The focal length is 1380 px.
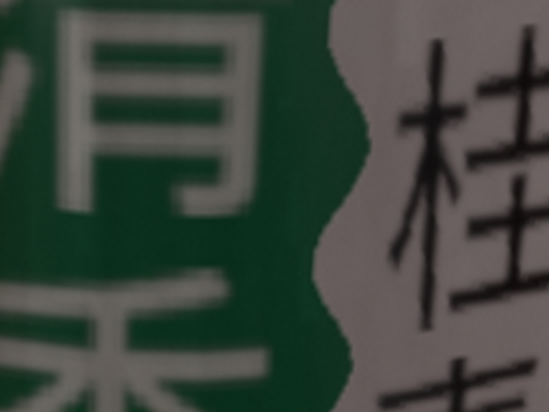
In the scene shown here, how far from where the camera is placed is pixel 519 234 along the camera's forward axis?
0.072 m

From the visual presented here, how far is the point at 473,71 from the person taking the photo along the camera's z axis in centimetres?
6.8

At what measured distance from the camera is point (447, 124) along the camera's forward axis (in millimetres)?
68

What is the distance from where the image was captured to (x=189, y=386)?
68 mm

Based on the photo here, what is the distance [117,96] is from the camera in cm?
6.3

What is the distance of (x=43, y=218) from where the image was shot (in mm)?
65

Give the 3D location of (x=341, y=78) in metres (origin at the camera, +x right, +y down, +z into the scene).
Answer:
(0.003, -0.006, 0.065)

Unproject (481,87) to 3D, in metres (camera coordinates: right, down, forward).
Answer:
(0.010, -0.006, 0.068)

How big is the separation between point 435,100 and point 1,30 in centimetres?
2.1

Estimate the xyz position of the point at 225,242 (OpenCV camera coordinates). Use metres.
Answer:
(-0.002, 0.002, 0.066)

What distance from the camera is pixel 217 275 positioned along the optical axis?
0.066 meters

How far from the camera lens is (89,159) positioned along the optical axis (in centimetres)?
6.4

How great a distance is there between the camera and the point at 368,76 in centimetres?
6.5
